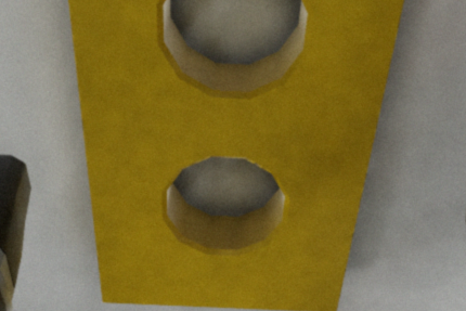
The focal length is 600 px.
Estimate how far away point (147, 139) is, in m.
0.120
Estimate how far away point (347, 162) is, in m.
0.123
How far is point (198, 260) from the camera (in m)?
0.140
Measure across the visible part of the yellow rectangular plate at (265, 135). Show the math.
True size ≈ 5.8 cm
Edges: (83, 135), (374, 135)
Size in the image = 374 - 83 = 291 px
